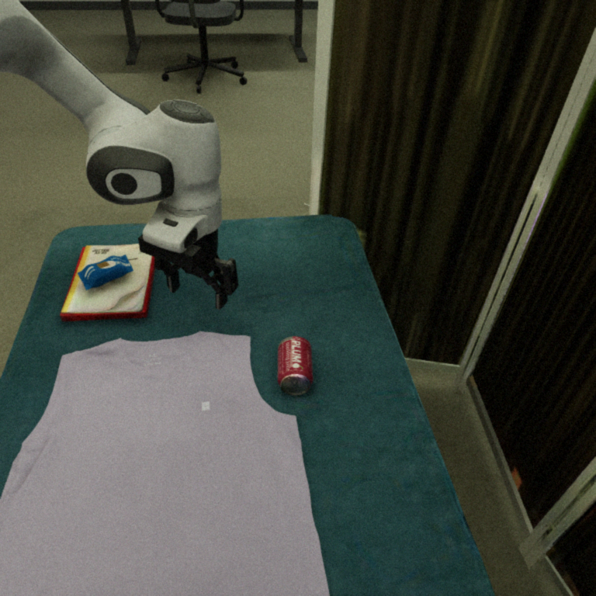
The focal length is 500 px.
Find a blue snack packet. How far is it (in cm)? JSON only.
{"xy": [112, 266], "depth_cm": 101.7}
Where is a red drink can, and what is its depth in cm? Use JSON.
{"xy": [289, 363], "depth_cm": 83.8}
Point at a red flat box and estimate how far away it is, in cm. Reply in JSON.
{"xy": [145, 307], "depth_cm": 98.3}
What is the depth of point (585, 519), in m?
1.103
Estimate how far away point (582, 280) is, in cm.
108.4
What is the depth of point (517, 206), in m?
1.277
